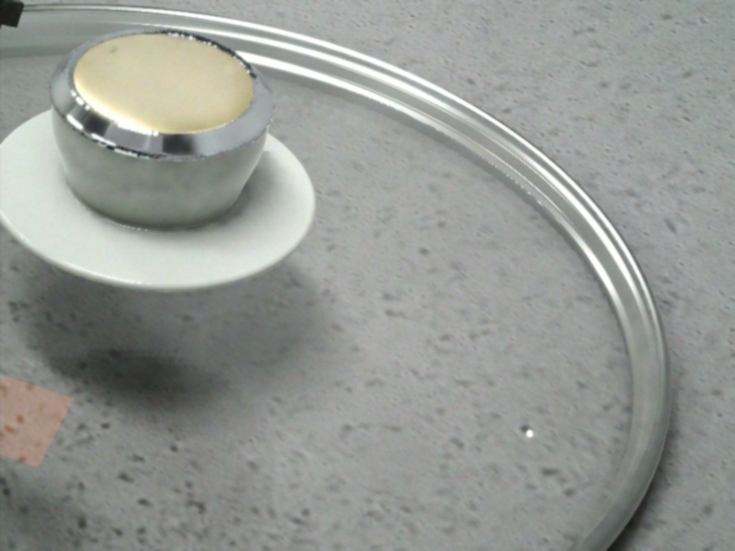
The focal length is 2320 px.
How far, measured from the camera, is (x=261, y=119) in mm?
470

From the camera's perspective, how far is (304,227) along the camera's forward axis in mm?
484

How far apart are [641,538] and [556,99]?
0.544 feet

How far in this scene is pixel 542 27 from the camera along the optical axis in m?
0.640

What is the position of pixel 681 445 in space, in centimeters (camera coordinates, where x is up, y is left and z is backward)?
(-3.7, -6.8, -50.5)

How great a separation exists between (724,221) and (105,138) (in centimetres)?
18.4

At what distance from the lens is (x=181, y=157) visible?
0.458 metres

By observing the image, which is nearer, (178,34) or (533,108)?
(178,34)

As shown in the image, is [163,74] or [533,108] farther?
[533,108]

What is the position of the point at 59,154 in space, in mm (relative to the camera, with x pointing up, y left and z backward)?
(25, 63, -476)

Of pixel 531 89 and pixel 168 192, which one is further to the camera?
pixel 531 89

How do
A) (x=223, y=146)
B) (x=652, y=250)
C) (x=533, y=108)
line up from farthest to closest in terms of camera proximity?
(x=533, y=108) > (x=652, y=250) > (x=223, y=146)

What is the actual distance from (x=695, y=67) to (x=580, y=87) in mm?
38

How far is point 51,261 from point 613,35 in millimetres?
229

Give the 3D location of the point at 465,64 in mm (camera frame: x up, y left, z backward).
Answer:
(56, -26, -618)

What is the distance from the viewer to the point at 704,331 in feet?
1.767

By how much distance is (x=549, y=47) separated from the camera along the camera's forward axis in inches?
24.87

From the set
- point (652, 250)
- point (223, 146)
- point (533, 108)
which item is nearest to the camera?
point (223, 146)

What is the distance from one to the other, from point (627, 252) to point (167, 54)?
0.125 m

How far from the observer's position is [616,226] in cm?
56.8

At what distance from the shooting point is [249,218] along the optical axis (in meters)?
0.482

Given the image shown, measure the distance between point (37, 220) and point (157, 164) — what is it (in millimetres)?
31

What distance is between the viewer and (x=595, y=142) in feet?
1.958
